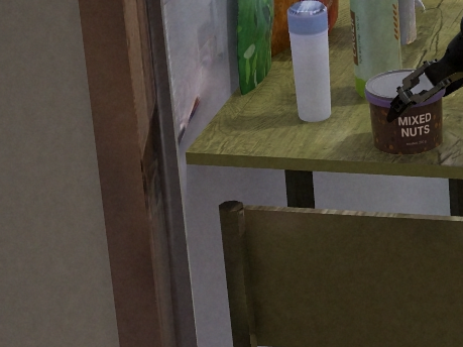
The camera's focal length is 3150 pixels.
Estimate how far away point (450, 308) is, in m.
3.584
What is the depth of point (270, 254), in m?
3.612
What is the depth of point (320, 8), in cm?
405.8
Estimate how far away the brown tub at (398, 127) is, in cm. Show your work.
Actual size: about 9.1 cm
Edges: (371, 129), (442, 125)
Size in the image = sqrt((442 - 371)^2 + (129 - 125)^2) = 71 px
Distance = focal length * actual size / size in the image = 3150 * 9.1 / 71 = 403.7 cm
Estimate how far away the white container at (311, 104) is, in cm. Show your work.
Actual size: about 4.6 cm
Edges: (294, 78), (329, 76)
Size in the image = sqrt((329 - 294)^2 + (78 - 76)^2) = 35 px
Distance = focal length * actual size / size in the image = 3150 * 4.6 / 35 = 414.0 cm
